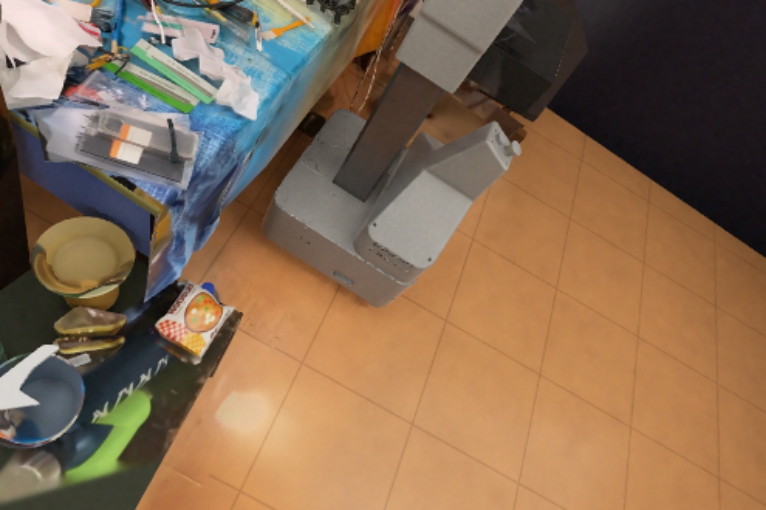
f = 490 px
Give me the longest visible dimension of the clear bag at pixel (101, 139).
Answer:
25.2 cm
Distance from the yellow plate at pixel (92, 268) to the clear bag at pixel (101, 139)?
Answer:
21.9 cm
